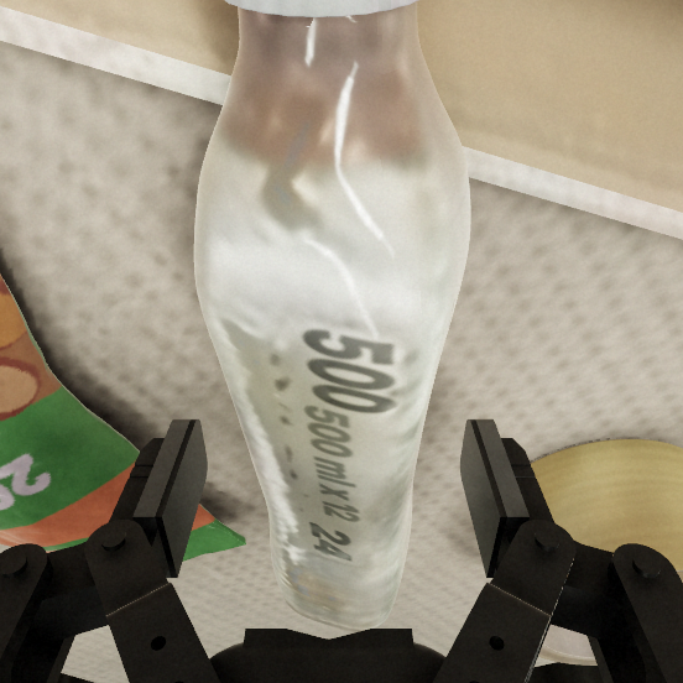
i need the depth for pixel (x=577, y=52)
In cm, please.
Pixel (x=577, y=52) sits about 10.9 centimetres away.

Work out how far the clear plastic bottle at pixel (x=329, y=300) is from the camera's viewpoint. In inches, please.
Somewhere near 3.5 inches.

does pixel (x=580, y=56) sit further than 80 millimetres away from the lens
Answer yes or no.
Yes

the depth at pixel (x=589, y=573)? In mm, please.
It's 115 millimetres away.

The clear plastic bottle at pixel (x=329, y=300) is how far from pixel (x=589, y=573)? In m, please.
That's roughly 0.082 metres.

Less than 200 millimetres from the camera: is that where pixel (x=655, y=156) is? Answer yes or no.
Yes

